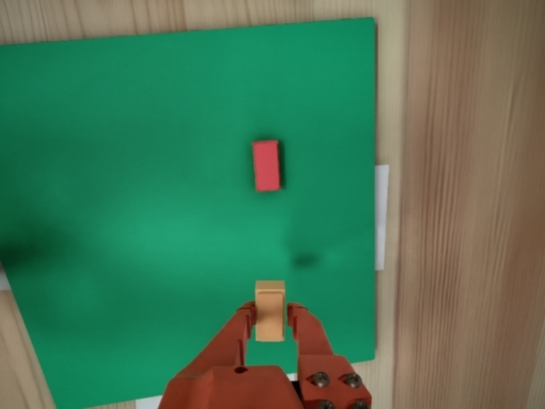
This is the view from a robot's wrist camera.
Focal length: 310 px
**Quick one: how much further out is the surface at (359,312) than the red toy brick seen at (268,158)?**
5.0 cm

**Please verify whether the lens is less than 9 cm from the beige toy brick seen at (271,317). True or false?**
false

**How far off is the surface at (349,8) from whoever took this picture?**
19.1 cm

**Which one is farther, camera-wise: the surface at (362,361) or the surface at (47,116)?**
the surface at (362,361)

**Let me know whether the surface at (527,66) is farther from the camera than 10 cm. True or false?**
true

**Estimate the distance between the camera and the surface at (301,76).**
19.0 cm

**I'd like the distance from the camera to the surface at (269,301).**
16.2 cm

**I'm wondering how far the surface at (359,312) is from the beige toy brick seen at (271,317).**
10.6 cm

